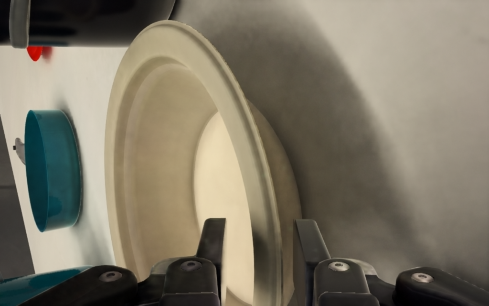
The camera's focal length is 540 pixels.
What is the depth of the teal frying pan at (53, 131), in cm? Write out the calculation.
Real size ~ 10.9 cm
Edge pixels: (34, 110), (66, 227)
Size in pixels = sqrt((66 - 34)**2 + (227 - 110)**2) = 121 px
Distance = focal length * real size / size in pixels = 540 * 10.9 / 121 = 48.6 cm
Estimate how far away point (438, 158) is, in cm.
15.0
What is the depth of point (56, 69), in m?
0.51
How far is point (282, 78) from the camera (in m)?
0.21
